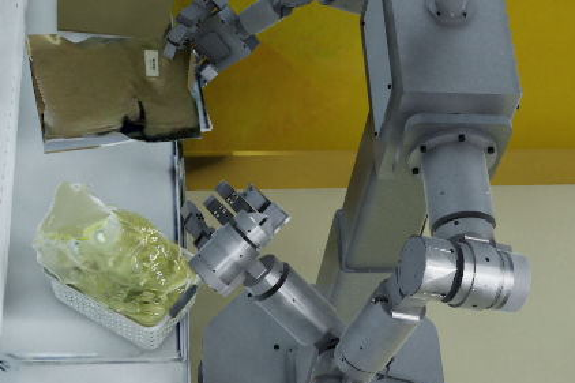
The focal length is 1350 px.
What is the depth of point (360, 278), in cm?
250.5
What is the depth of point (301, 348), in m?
2.95
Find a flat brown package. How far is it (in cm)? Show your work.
Location: (89, 71)
Edges: (39, 86), (190, 92)
Size in pixels = sqrt((190 - 39)**2 + (92 - 86)**2) = 151 px
True size ~ 25.8 cm
Distance from the camera = focal length * true size / size in pixels = 1350 * 25.8 / 151 = 230.7 cm
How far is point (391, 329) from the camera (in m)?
1.85
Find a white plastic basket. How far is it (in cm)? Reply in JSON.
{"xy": [76, 301], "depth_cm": 224.6}
